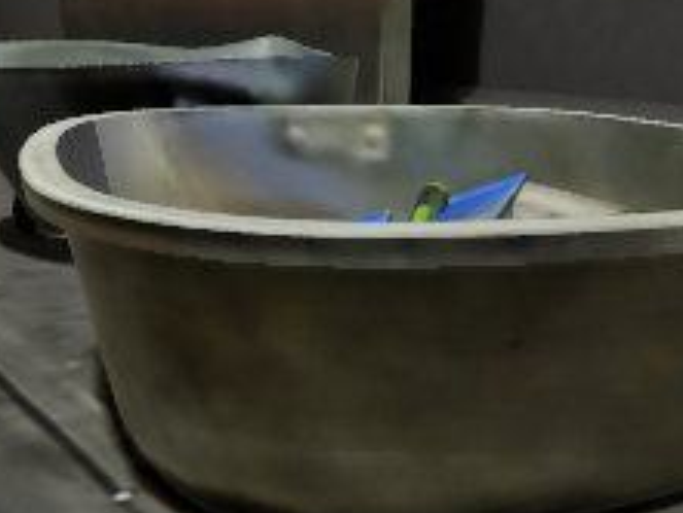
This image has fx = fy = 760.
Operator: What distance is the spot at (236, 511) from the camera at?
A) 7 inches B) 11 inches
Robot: A
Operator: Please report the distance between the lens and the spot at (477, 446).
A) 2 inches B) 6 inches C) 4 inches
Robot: B
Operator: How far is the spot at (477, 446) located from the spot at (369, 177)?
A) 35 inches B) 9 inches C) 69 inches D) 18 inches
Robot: B
